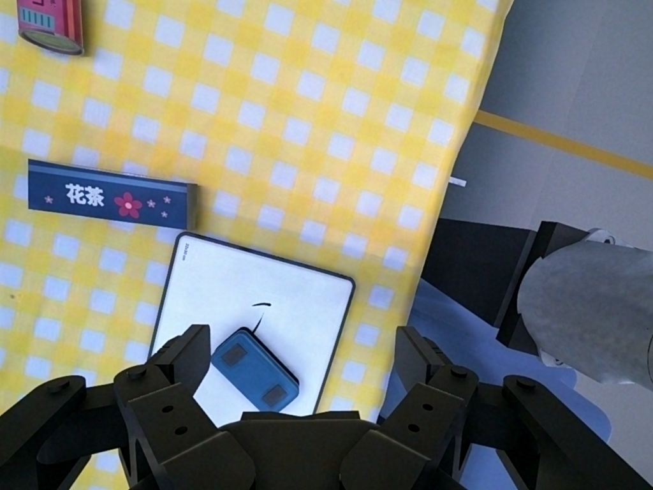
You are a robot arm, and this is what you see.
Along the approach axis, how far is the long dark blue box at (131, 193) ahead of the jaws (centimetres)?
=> The forward offset of the long dark blue box at (131, 193) from the gripper's fingertips along the approach axis is 20.4 cm.
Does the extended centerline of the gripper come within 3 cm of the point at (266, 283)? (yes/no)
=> No
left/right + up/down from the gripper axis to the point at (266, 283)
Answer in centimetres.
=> In the gripper frame, pointing the fingers straight at the point at (266, 283) calls for a shift of 5.2 cm left and 3.7 cm down.
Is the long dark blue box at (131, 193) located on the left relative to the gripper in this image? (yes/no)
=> Yes
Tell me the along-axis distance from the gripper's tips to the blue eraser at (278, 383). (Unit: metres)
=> The approach-axis offset between the TCP and the blue eraser at (278, 383) is 0.216 m.
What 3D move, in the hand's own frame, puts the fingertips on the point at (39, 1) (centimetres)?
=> In the end effector's own frame, reaching the point at (39, 1) takes a move of 25.1 cm left, 25.3 cm up and 19.3 cm forward.
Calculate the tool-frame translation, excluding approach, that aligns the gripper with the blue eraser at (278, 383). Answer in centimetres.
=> The alignment correction needed for the blue eraser at (278, 383) in the tool frame is 3.7 cm left and 15.9 cm down.
